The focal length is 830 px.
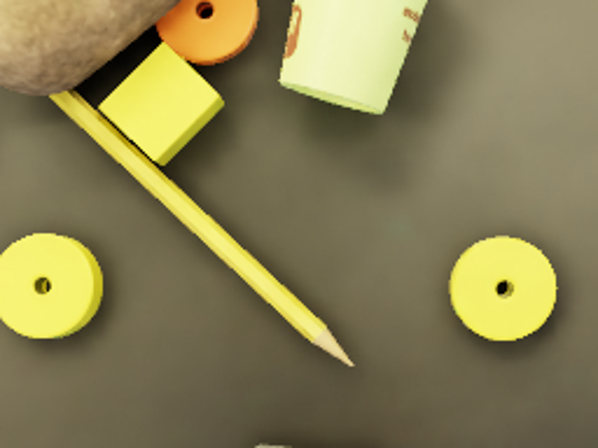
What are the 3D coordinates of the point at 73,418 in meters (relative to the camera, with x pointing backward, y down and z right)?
(-0.301, 0.070, -0.080)

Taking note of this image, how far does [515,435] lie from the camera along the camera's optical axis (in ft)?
0.936

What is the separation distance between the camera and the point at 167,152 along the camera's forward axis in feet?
0.961

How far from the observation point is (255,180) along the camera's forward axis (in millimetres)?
301

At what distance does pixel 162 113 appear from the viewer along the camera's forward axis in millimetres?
291

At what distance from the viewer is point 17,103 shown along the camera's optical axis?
312mm

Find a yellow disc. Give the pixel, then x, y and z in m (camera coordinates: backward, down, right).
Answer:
[491,311], at (-0.280, 0.030, 0.067)

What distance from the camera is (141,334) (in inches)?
11.84

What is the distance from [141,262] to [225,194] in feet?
0.127

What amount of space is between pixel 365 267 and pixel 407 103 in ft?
0.200

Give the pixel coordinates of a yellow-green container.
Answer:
(335,12)

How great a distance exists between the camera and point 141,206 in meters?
0.305

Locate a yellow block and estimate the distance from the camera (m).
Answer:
[164, 124], 0.290 m

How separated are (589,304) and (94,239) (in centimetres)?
17.9

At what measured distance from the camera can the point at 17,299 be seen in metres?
0.296

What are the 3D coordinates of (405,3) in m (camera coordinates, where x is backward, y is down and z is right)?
(-0.265, -0.070, 0.034)

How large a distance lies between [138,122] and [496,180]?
0.127 m
